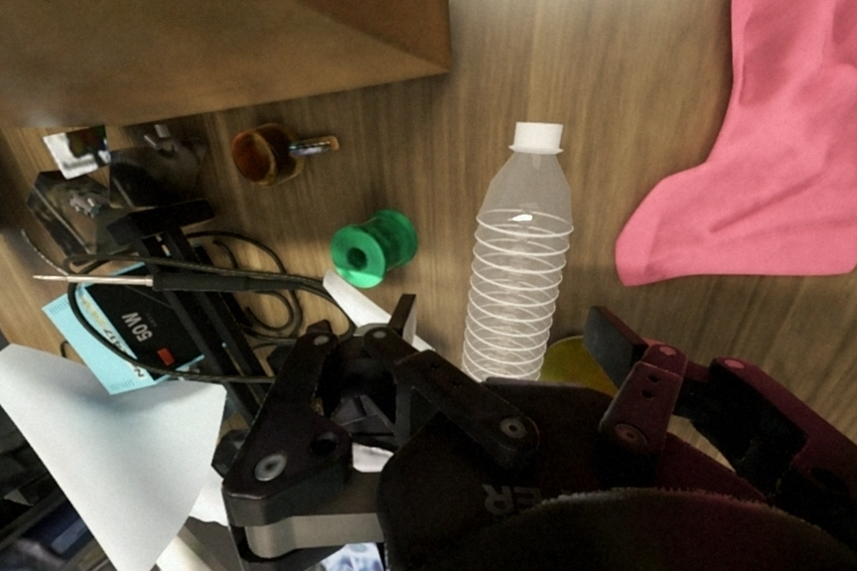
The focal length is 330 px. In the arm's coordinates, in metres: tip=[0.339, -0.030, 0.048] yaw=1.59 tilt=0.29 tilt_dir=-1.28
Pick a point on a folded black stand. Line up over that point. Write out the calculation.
Folded black stand: at (132, 231)
Going straight down, the gripper lands at: (504, 280)
Gap right in the image ≈ -0.305 m
Gap up in the image ≈ -0.008 m (measured in the arm's xy plane; from this camera angle, the point appears above the landing spot)
Image right, in the arm's axes = (cos(yaw), sin(yaw)) = (cos(1.59), sin(1.59)) = (-0.019, 1.000)
Image up, in the arm's axes = (-sin(yaw), cos(yaw)) = (-1.000, -0.019)
Move = gap right * image right + gap up * image up = -0.305 * (-0.019, 1.000) + (-0.008) * (-1.000, -0.019) = (0.014, -0.305) m
Goal = tip + move = (0.339, -0.030) + (0.014, -0.305) = (0.353, -0.335) m
Distance to move = sqrt(0.014^2 + (-0.305)^2) = 0.305 m
Lined up before moving (within 0.02 m)? 0.305 >= 0.02, so no
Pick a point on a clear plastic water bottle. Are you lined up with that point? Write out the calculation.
Clear plastic water bottle: at (540, 222)
Going straight down, the gripper lands at: (504, 280)
Gap right in the image ≈ 0.015 m
Gap up in the image ≈ 0.038 m
Image right, in the arm's axes = (cos(yaw), sin(yaw)) = (cos(1.59), sin(1.59)) = (-0.019, 1.000)
Image up, in the arm's axes = (-sin(yaw), cos(yaw)) = (-1.000, -0.019)
Move = gap right * image right + gap up * image up = 0.015 * (-0.019, 1.000) + 0.038 * (-1.000, -0.019) = (-0.038, 0.014) m
Goal = tip + move = (0.339, -0.030) + (-0.038, 0.014) = (0.301, -0.016) m
Distance to move = sqrt((-0.038)^2 + 0.014^2) = 0.040 m
Lined up (within 0.02 m)? 0.040 >= 0.02, so no
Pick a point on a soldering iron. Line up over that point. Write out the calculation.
Soldering iron: at (181, 280)
Going straight down, the gripper lands at: (504, 280)
Gap right in the image ≈ -0.271 m
Gap up in the image ≈ -0.049 m
Image right, in the arm's axes = (cos(yaw), sin(yaw)) = (cos(1.59), sin(1.59)) = (-0.019, 1.000)
Image up, in the arm's axes = (-sin(yaw), cos(yaw)) = (-1.000, -0.019)
Move = gap right * image right + gap up * image up = -0.271 * (-0.019, 1.000) + (-0.049) * (-1.000, -0.019) = (0.054, -0.270) m
Goal = tip + move = (0.339, -0.030) + (0.054, -0.270) = (0.393, -0.300) m
Distance to move = sqrt(0.054^2 + (-0.270)^2) = 0.275 m
Lined up before moving (within 0.02 m)? 0.275 >= 0.02, so no
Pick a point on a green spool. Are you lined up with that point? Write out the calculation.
Green spool: at (360, 268)
Going straight down, the gripper lands at: (504, 280)
Gap right in the image ≈ -0.113 m
Gap up in the image ≈ -0.022 m (measured in the arm's xy plane; from this camera angle, the point appears above the landing spot)
Image right, in the arm's axes = (cos(yaw), sin(yaw)) = (cos(1.59), sin(1.59)) = (-0.019, 1.000)
Image up, in the arm's axes = (-sin(yaw), cos(yaw)) = (-1.000, -0.019)
Move = gap right * image right + gap up * image up = -0.113 * (-0.019, 1.000) + (-0.022) * (-1.000, -0.019) = (0.024, -0.113) m
Goal = tip + move = (0.339, -0.030) + (0.024, -0.113) = (0.363, -0.143) m
Distance to move = sqrt(0.024^2 + (-0.113)^2) = 0.116 m
Lined up (within 0.02 m)? 0.116 >= 0.02, so no
